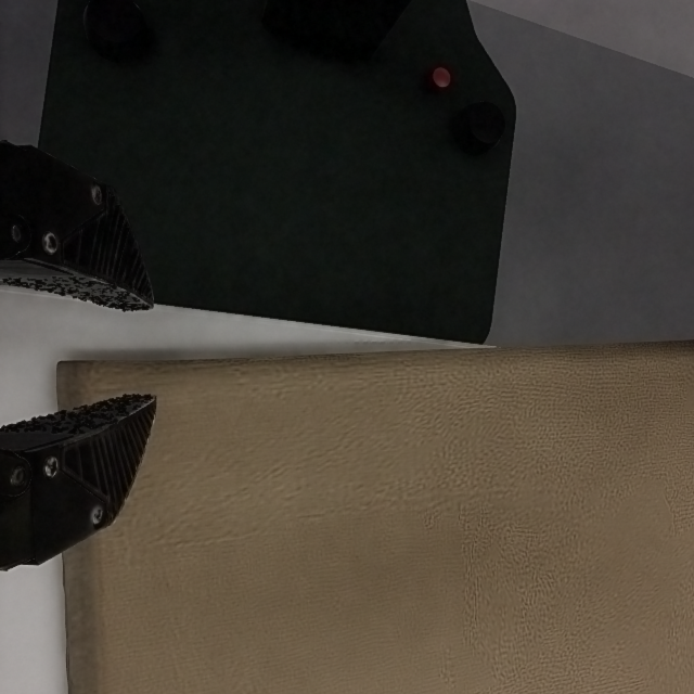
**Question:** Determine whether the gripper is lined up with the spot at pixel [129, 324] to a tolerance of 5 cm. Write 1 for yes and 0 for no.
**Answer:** 1

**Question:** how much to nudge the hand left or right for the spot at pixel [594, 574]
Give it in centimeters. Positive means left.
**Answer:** -19.0

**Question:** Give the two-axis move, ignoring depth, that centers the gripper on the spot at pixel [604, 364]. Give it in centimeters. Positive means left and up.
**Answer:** -19.4, -0.6

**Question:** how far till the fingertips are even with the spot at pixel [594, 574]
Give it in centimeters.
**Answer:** 11.4

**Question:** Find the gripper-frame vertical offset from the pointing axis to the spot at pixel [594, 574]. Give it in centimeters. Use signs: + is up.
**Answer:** -11.5

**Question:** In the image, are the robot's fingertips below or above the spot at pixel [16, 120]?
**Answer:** below

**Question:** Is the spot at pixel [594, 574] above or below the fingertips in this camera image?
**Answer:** below

